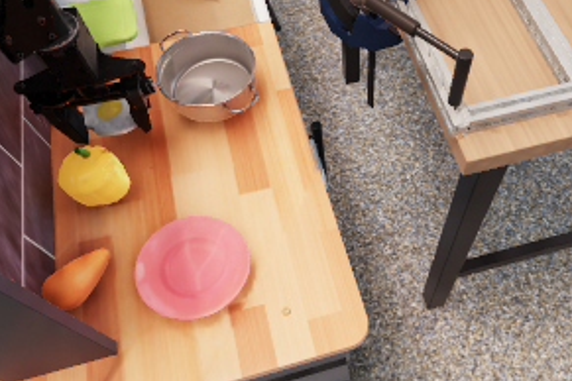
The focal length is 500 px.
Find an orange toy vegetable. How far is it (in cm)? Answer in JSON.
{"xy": [87, 272], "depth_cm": 41.1}
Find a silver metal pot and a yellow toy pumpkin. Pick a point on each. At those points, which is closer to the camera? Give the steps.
Silver metal pot: at (205, 85), depth ≈ 51.9 cm
Yellow toy pumpkin: at (83, 179), depth ≈ 42.5 cm
Depths: 42.5 < 51.9
Answer: yellow toy pumpkin
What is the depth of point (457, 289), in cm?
98.8
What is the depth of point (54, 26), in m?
0.344
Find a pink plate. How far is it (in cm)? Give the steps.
Position in the image: (183, 270)
Edge pixels: (136, 268), (249, 268)
Span in pixels = 249 - 136 = 113 px
Actual span ≈ 9.5 cm
Distance = focal length × actual span / span in pixels = 500 × 9.5 / 113 = 42.0 cm
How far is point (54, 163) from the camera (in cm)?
48.1
